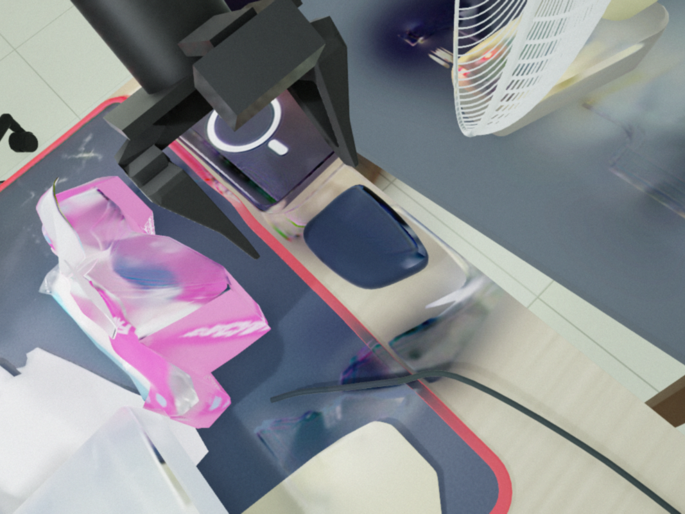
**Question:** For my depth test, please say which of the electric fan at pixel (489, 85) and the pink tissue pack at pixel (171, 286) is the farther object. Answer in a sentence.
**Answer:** The electric fan is more distant.

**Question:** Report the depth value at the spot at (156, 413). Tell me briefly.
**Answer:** Roughly 328mm from the viewpoint.

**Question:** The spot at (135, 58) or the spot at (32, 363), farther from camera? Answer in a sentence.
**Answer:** The farther one is the spot at (32, 363).

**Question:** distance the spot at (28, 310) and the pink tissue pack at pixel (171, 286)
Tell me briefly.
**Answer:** Looks like 153mm.

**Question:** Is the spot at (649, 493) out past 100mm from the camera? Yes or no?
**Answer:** yes

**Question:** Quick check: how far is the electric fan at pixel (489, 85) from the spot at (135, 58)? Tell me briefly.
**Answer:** About 380mm.

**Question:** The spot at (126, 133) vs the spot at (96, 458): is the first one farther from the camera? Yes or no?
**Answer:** no

